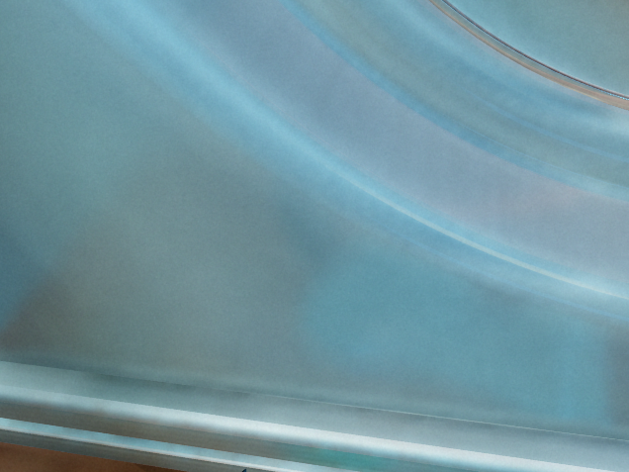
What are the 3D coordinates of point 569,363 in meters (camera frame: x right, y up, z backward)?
(0.049, -0.024, -0.085)

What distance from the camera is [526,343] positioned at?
3.31 inches

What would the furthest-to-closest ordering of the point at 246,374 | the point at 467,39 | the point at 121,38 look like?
the point at 246,374 → the point at 467,39 → the point at 121,38

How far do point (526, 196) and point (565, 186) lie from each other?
0.011 meters

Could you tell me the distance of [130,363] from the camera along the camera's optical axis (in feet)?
0.396

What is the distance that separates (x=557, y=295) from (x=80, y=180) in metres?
0.080

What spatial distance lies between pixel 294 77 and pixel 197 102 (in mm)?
16

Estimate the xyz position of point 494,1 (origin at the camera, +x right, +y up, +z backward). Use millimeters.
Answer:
(41, 54, -104)

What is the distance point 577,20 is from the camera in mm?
118

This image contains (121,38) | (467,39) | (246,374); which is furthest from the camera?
(246,374)

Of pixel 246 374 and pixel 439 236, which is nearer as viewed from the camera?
pixel 439 236

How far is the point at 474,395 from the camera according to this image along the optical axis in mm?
100

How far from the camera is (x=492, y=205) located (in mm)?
80

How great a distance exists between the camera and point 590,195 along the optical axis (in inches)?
3.46

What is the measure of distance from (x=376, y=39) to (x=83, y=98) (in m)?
0.046

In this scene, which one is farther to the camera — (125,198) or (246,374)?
(246,374)

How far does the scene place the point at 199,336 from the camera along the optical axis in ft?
0.347

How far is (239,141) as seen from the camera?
2.67 inches

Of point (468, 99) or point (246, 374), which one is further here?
point (246, 374)

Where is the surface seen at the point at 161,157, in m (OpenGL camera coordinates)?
(-0.022, 0.012, -0.073)

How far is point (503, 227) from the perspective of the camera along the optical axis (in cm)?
7.8

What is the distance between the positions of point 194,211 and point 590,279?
6.7 centimetres

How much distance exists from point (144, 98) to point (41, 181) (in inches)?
1.12
